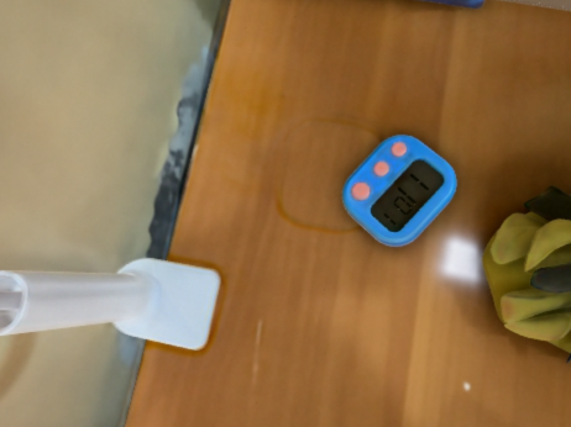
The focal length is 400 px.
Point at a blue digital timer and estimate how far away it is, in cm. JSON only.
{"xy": [396, 203], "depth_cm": 26.2}
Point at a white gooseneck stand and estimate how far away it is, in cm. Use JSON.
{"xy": [184, 322], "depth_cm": 27.8}
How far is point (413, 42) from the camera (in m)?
0.299
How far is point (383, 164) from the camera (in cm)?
26.7
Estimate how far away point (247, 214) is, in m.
0.292
